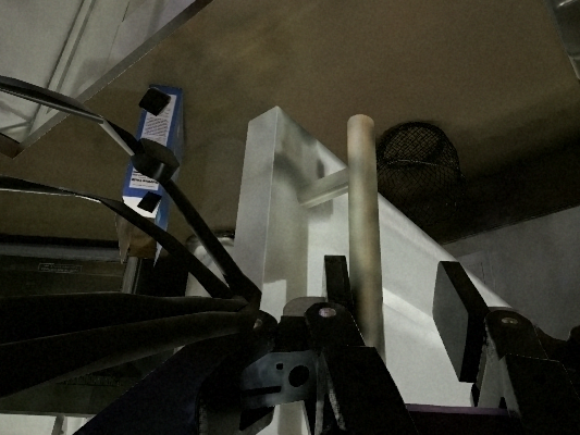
Q1. Give me the depth of the black round basket at (411, 126).
A1. 869 millimeters

Q2. At what distance from the camera does the spot at (541, 185) appear?
A2. 907 millimeters

Q3. Which one is more in the foreground, the spot at (350, 226) or the spot at (249, 62)?
A3. The spot at (350, 226)

Q4. I'm trying to figure out how much farther back the spot at (176, 269) is than the spot at (538, 22). Any idea?
A4. 774 millimeters

Q5. How far is the spot at (224, 62) from where the picture was taken?
A5. 770 millimeters

Q6. distance camera the spot at (326, 81)
A6. 790 millimeters

Q7. I'd like to know the distance between the spot at (538, 22) and the black round basket at (411, 126).
A7. 258 millimeters

Q8. What's the 3D distance the spot at (326, 81) to the spot at (541, 185)?
A8. 454 millimeters

